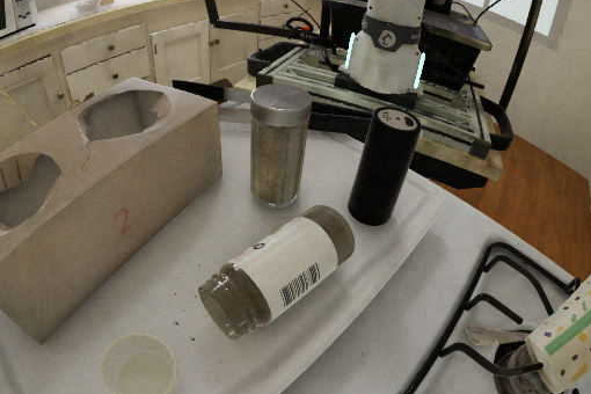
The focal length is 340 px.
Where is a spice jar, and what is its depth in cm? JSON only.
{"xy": [304, 243], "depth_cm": 20.2}
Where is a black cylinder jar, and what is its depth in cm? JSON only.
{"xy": [391, 122], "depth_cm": 22.1}
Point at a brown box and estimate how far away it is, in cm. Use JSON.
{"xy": [92, 165], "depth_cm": 20.0}
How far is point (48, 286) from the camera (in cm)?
17.7
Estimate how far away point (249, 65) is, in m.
0.747
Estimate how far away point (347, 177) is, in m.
0.318
